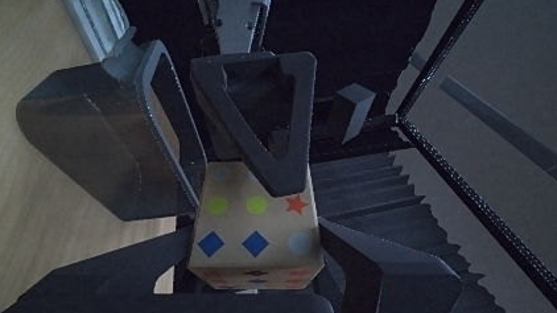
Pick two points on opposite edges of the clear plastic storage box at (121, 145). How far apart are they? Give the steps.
Physical size: about 18.9 cm
Opposite edges: (69, 177), (188, 106)
Apparent size = sqrt((188 - 69)^2 + (177 - 106)^2) = 139 px
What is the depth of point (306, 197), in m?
0.098
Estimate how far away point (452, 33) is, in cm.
117.8
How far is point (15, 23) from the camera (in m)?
0.210
